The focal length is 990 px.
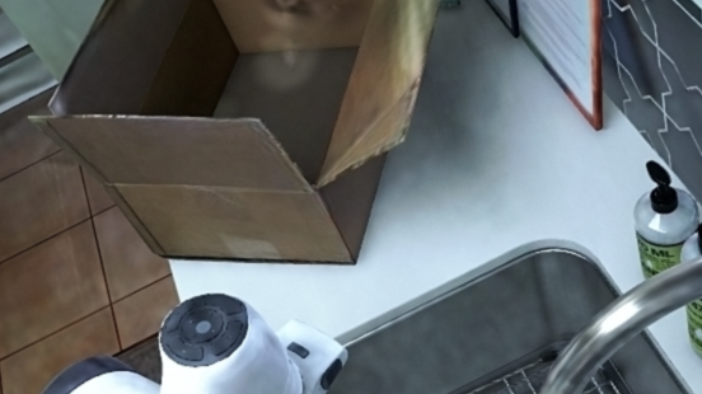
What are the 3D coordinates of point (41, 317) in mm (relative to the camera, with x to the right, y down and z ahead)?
(-844, 327, 2682)

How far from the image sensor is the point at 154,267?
2.664 m

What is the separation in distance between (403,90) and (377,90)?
2.58 inches

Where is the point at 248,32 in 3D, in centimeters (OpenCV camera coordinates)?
(-16.4, -26.3, 158.3)

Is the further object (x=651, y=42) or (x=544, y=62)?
(x=544, y=62)

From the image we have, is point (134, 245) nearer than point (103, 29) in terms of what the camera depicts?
No

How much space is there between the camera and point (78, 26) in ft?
5.724

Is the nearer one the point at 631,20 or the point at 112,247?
the point at 631,20

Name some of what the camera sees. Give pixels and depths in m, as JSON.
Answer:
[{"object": "metal tap spout", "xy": [609, 329], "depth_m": 0.710}, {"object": "brown cardboard box", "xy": [304, 104], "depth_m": 1.504}, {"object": "sink bottom grid", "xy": [552, 353], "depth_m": 1.371}]

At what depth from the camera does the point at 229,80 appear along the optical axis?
1595mm

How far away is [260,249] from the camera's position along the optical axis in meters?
1.322

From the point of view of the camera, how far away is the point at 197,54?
4.936 ft

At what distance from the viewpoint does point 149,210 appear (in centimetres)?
130.7

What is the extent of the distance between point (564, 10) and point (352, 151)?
33.8 centimetres

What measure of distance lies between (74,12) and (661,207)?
111.2cm

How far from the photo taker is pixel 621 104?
1298 mm

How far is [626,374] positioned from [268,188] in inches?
20.56

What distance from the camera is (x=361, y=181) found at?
1304mm
